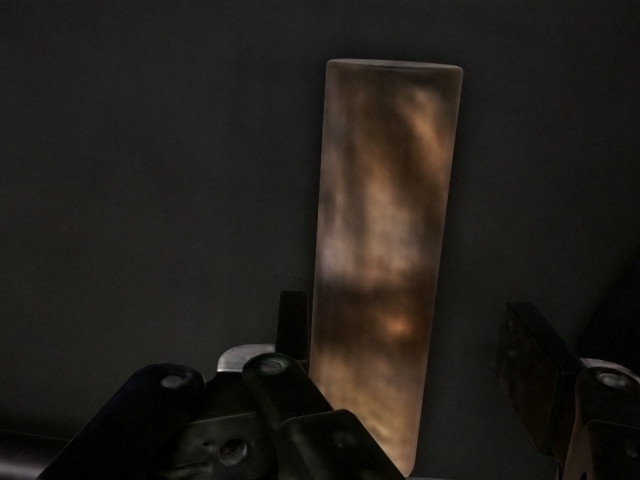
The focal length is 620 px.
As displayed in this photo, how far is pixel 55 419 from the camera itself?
205mm

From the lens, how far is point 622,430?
9.9 centimetres

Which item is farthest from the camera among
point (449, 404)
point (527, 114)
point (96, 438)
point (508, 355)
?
point (449, 404)

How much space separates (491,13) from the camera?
16.9 centimetres

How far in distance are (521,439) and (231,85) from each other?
0.492 ft

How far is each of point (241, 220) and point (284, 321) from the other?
0.05 metres

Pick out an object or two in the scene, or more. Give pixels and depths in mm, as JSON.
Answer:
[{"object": "brown block", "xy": [375, 139], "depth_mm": 146}]

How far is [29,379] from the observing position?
200mm

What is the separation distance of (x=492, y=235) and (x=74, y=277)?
0.420 feet

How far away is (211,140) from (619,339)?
0.428 feet

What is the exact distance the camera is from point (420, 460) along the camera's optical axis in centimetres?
21.5

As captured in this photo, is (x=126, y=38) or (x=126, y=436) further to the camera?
(x=126, y=38)

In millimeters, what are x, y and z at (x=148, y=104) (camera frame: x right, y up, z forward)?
(-48, 38, 174)

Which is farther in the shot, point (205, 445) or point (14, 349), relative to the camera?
point (14, 349)

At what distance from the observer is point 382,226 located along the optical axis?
152mm

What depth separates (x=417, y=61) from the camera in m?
0.17

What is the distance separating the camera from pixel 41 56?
168 millimetres

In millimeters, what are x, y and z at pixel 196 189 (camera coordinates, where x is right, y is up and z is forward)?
(-36, 15, 182)
